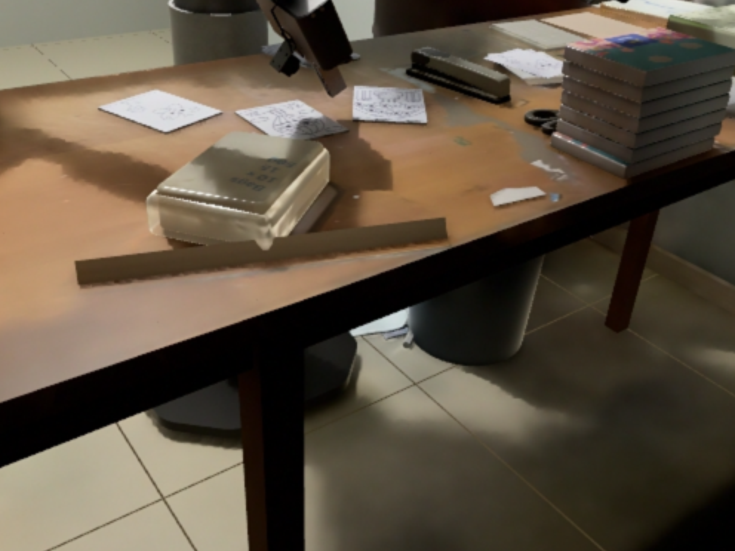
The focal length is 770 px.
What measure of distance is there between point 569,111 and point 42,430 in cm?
64.5

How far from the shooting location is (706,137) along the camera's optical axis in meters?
0.910

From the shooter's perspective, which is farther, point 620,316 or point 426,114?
point 620,316

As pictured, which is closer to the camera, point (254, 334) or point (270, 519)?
point (254, 334)

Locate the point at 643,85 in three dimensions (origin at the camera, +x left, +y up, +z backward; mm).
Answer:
(-286, 197, -784)

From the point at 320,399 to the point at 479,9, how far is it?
971mm

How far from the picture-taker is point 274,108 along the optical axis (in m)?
0.978

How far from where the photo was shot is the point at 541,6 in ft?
5.878

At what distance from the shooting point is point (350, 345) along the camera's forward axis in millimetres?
1860

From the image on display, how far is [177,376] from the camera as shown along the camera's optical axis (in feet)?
2.067

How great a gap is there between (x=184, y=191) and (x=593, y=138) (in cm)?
46.7

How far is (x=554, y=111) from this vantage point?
0.997 metres

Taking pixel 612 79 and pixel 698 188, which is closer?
pixel 612 79

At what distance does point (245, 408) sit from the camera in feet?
2.376

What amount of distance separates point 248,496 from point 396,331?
1.208 meters

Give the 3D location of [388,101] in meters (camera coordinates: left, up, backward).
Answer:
(-0.029, 0.231, -1.013)

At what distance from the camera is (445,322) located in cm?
182.5
